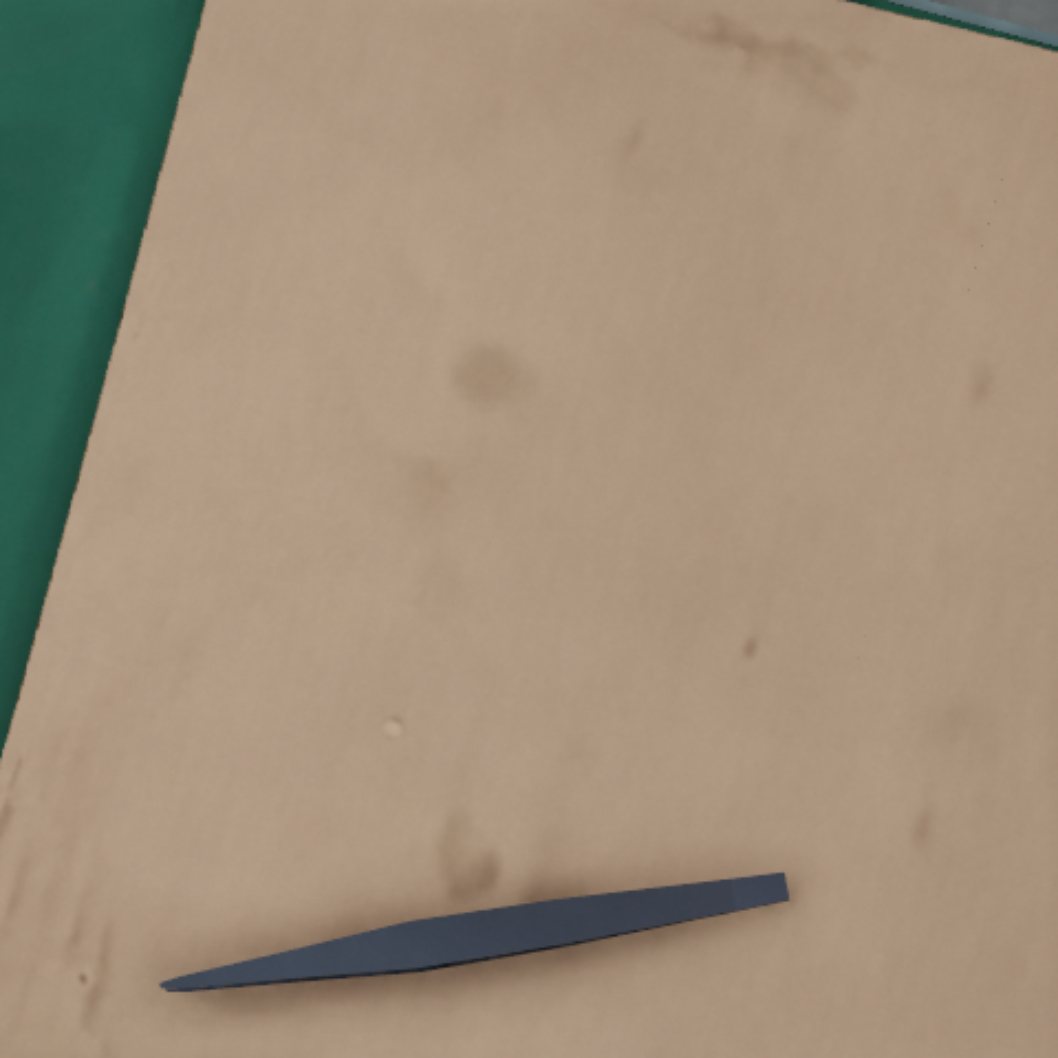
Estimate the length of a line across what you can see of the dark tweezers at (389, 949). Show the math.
Physical size ≈ 11.8 cm
Endpoints: (158, 984), (788, 890)
Apparent size = √((788 - 158)² + (984 - 890)²) = 637 px
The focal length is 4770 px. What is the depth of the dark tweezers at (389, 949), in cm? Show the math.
Depth = focal length · physical size / apparent size = 4770 · 11.8 / 637 = 88.4 cm
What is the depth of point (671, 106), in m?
0.914
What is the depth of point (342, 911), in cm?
89.9
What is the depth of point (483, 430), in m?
0.910
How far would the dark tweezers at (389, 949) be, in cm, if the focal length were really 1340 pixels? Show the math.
Depth = focal length · physical size / apparent size = 1340 · 11.8 / 637 = 24.8 cm
